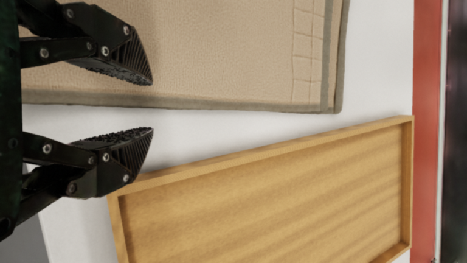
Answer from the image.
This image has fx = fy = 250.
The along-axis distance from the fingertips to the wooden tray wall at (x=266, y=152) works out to 0.09 metres.
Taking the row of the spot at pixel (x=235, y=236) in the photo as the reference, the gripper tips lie above it.
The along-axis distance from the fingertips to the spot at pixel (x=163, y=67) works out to 0.04 metres.
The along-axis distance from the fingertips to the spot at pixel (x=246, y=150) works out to 0.10 metres.
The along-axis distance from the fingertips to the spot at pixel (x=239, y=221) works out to 0.09 metres.
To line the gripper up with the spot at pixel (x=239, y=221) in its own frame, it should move 0.07 metres to the right and 0.13 metres down.
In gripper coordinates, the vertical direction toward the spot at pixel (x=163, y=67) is up.
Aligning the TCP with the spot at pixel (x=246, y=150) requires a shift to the right.
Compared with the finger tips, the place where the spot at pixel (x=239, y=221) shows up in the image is lower.
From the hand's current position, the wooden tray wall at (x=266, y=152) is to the right.
